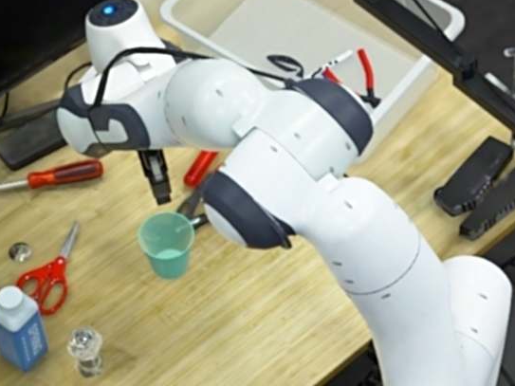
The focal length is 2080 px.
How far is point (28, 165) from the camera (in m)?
3.132
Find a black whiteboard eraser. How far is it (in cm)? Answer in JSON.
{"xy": [16, 157], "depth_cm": 311.1}
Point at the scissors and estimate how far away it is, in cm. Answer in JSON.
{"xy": [60, 261], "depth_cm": 302.5}
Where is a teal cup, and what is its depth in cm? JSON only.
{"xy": [163, 246], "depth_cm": 303.2}
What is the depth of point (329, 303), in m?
2.988
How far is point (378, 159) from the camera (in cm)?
312.6
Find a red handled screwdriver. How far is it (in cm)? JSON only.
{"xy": [64, 172], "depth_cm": 308.8}
